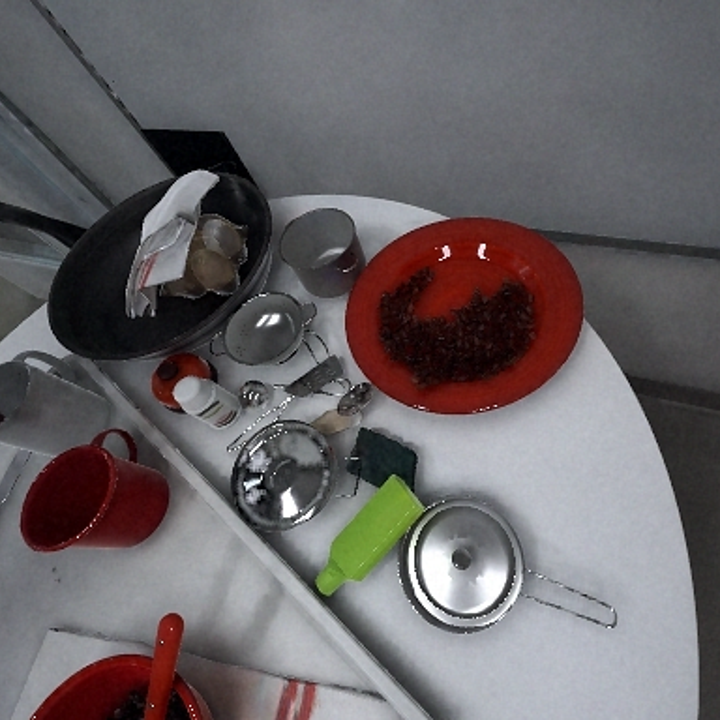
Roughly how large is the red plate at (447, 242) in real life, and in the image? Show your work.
Actual size ≈ 25.7 cm
Edges: (345, 315), (583, 315)
Size in the image = 583 − 345 = 238 px
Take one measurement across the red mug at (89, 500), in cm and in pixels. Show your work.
Actual size ≈ 10.3 cm
Edges: (64, 452), (115, 548)
Size in the image = √((115 − 64)² + (548 − 452)²) = 109 px
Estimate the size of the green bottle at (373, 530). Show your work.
Actual size ≈ 11.4 cm
Edges: (320, 590), (410, 490)
Size in the image = √((410 − 320)² + (590 − 490)²) = 135 px
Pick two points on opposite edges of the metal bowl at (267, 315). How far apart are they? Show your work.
Actual size ≈ 9.2 cm
Edges: (250, 365), (276, 292)
Size in the image = √((276 − 250)² + (365 − 292)²) = 77 px
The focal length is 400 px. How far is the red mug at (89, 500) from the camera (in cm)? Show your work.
Distance from the camera = focal length × actual size ÷ size in the image = 400 × 10.3 ÷ 109 = 37.8 cm
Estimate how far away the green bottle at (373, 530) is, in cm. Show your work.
Distance from the camera = focal length × actual size ÷ size in the image = 400 × 11.4 ÷ 135 = 33.8 cm
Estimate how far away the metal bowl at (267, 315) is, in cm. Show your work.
Distance from the camera = focal length × actual size ÷ size in the image = 400 × 9.2 ÷ 77 = 47.8 cm
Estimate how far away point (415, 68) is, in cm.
52.8
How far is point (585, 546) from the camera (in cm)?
33.7
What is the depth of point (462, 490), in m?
0.376
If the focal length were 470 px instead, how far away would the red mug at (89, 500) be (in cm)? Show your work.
Distance from the camera = focal length × actual size ÷ size in the image = 470 × 10.3 ÷ 109 = 44.4 cm
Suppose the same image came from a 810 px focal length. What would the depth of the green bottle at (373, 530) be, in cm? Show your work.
Distance from the camera = focal length × actual size ÷ size in the image = 810 × 11.4 ÷ 135 = 68.4 cm
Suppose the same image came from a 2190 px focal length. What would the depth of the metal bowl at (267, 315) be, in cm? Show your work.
Distance from the camera = focal length × actual size ÷ size in the image = 2190 × 9.2 ÷ 77 = 261.7 cm
